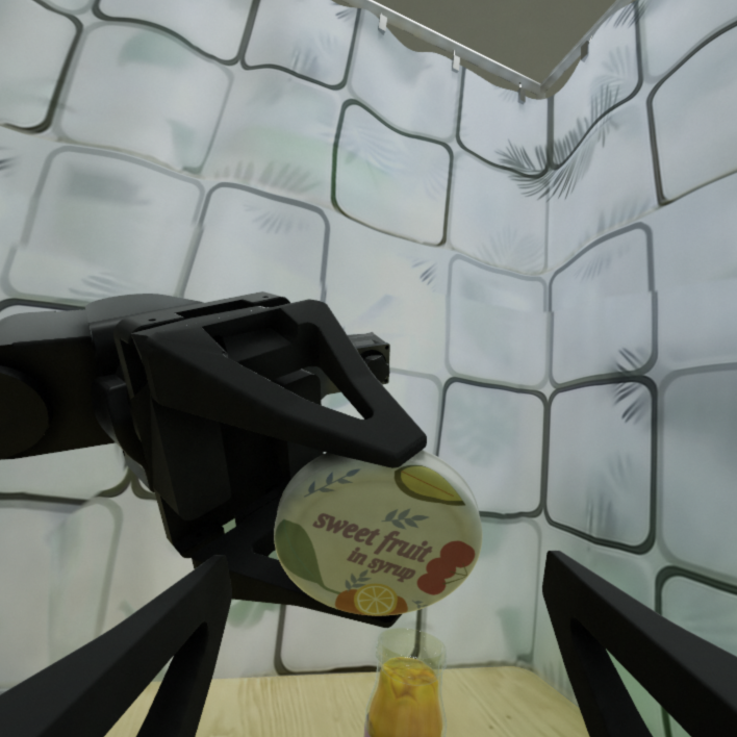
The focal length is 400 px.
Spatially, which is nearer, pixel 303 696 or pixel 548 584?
pixel 548 584

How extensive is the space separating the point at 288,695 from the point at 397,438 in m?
0.488

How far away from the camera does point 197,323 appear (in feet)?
0.418

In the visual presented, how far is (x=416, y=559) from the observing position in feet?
0.373

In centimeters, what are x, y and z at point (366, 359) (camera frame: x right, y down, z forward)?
(-0.1, -0.4, 22.0)

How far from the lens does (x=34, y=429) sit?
18.5 cm

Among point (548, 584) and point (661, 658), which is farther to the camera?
point (548, 584)

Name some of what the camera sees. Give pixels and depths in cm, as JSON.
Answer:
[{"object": "orange jar", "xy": [408, 664], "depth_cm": 28.9}]

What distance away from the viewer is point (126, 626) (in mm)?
71

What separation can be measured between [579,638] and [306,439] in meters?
0.077

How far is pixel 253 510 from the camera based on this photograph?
0.169 metres

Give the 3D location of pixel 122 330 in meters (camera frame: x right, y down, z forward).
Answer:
(-0.080, -0.012, 0.132)

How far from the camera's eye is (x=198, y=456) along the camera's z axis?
142 millimetres

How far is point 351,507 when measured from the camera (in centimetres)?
10.7

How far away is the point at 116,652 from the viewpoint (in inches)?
2.53

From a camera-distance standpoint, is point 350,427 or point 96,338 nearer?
point 350,427

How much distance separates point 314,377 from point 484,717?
48.6 cm

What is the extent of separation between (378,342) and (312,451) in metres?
0.075
